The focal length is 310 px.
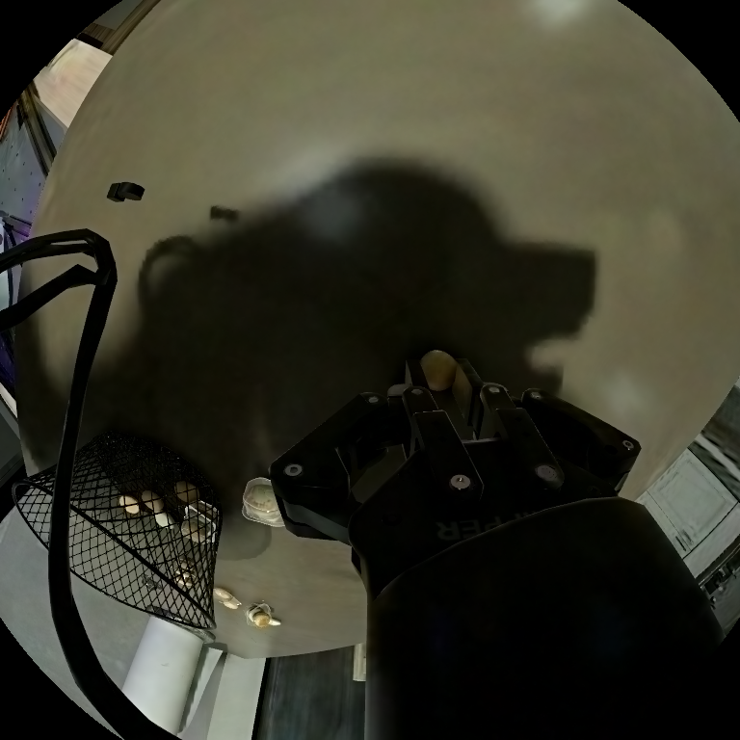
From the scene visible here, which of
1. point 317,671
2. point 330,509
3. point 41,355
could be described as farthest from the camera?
point 317,671

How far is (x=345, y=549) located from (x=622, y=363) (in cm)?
27.6

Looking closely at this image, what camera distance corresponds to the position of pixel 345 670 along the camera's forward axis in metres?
0.64

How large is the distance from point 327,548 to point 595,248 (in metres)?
0.31

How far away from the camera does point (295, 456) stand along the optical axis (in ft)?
0.30

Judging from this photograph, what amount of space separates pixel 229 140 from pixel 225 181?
25 millimetres

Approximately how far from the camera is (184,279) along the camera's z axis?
151mm

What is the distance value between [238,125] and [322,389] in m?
0.16

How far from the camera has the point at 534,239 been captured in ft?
0.46

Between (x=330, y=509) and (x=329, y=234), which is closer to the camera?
(x=330, y=509)

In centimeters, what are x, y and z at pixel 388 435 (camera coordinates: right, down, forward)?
(0.8, 2.7, 12.5)

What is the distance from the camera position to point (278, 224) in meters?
0.14

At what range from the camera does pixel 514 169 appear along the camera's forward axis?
4.91 inches

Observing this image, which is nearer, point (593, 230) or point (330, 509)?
point (330, 509)

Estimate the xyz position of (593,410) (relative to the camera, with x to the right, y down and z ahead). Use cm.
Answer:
(16.5, 3.0, 18.4)

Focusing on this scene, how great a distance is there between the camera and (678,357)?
0.17 meters

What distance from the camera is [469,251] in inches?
5.70
